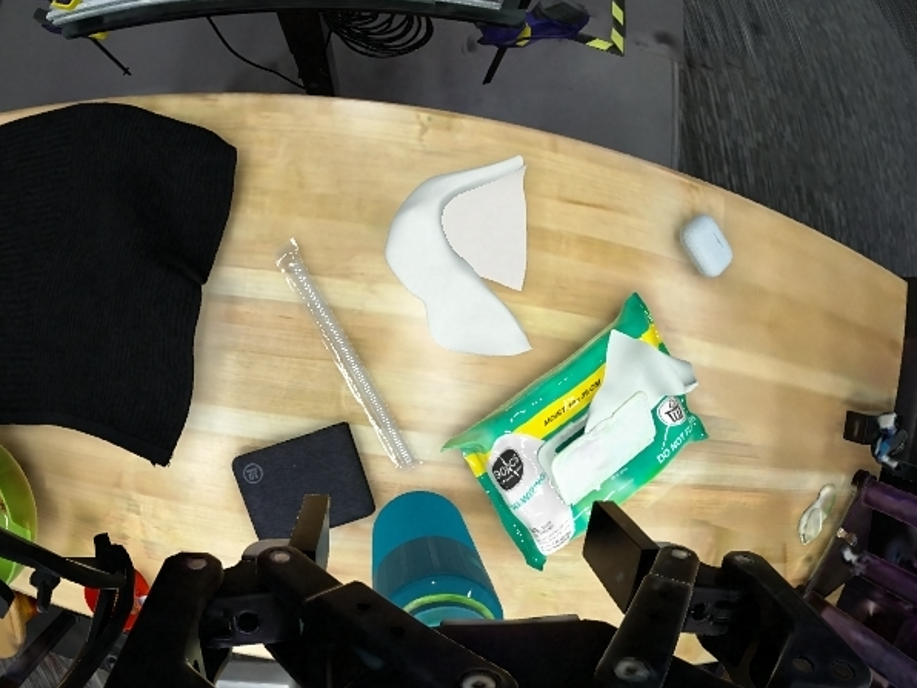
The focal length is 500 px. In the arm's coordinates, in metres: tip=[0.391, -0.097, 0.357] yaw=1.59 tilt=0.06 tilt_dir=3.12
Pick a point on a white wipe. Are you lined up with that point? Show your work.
White wipe: at (460, 247)
Spot straight below the gripper: (407, 393)
Gap right in the image ≈ 0.043 m
Gap up in the image ≈ 0.138 m
Image right, in the arm's axes = (cos(yaw), sin(yaw)) = (cos(1.59), sin(1.59)) = (-0.019, 1.000)
Image up, in the arm's axes = (-sin(yaw), cos(yaw)) = (-1.000, -0.019)
Move = gap right × image right + gap up × image up = 0.043 × (-0.019, 1.000) + 0.138 × (-1.000, -0.019) = (-0.139, 0.040) m
Target = tip + move = (0.391, -0.097) + (-0.139, 0.040) = (0.252, -0.057) m
Length of the move = √((-0.139)² + 0.040²) = 0.145 m
Lined up (within 0.02 m)? 0.145 ≥ 0.02, so no
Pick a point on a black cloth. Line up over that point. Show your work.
Black cloth: at (110, 316)
Spot straight below the gripper: (407, 393)
Gap right in the image ≈ -0.277 m
Gap up in the image ≈ 0.066 m
Image right, in the arm's axes = (cos(yaw), sin(yaw)) = (cos(1.59), sin(1.59)) = (-0.019, 1.000)
Image up, in the arm's axes = (-sin(yaw), cos(yaw)) = (-1.000, -0.019)
Move = gap right × image right + gap up × image up = -0.277 × (-0.019, 1.000) + 0.066 × (-1.000, -0.019) = (-0.061, -0.278) m
Target = tip + move = (0.391, -0.097) + (-0.061, -0.278) = (0.330, -0.375) m
Length of the move = √((-0.061)² + (-0.278)²) = 0.285 m
Lined up to begin with (within 0.02 m)? 0.285 ≥ 0.02, so no
